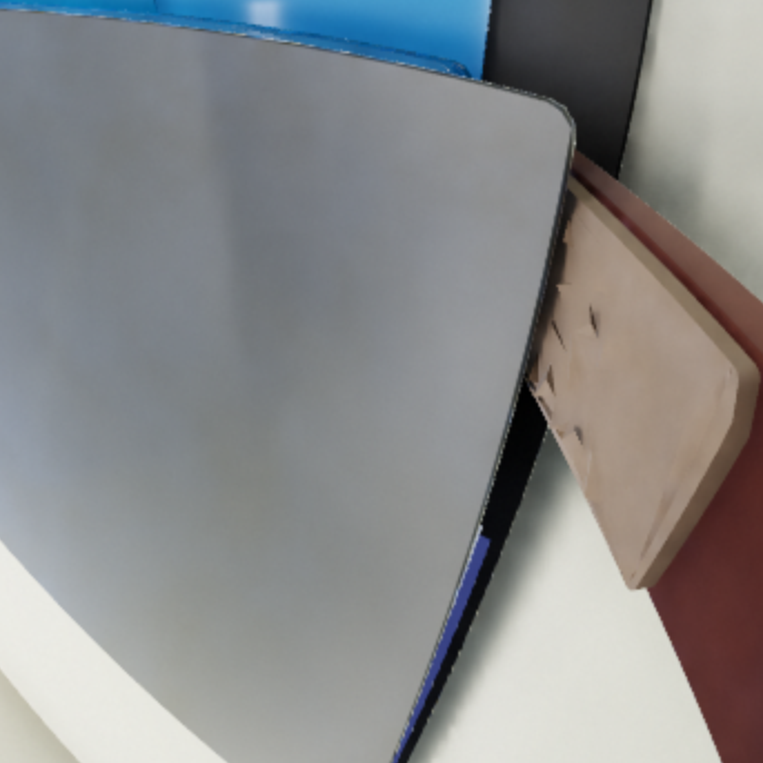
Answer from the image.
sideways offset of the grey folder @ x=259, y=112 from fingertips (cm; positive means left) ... -0.3
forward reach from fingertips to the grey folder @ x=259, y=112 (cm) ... 1.2
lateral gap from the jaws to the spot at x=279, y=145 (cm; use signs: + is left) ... -0.5
